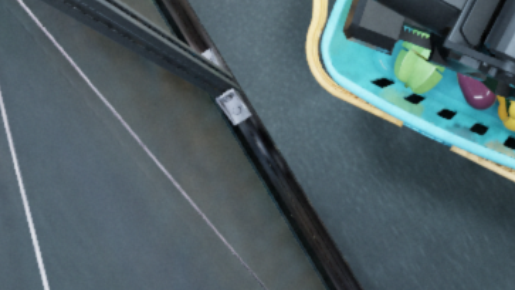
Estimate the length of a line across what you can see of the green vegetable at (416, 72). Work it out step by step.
Physical span ≈ 4.3 cm
Edge pixels: (397, 56), (432, 87)
Span in pixels = √((432 - 397)² + (87 - 56)²) = 47 px
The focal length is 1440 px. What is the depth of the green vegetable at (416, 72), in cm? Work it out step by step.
Distance from the camera = focal length · physical span / span in pixels = 1440 · 4.3 / 47 = 131.7 cm
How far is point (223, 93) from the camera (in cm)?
134.7
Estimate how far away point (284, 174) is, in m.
1.342
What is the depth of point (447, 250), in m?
1.324
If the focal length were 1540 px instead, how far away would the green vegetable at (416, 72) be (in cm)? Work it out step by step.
Distance from the camera = focal length · physical span / span in pixels = 1540 · 4.3 / 47 = 140.9 cm
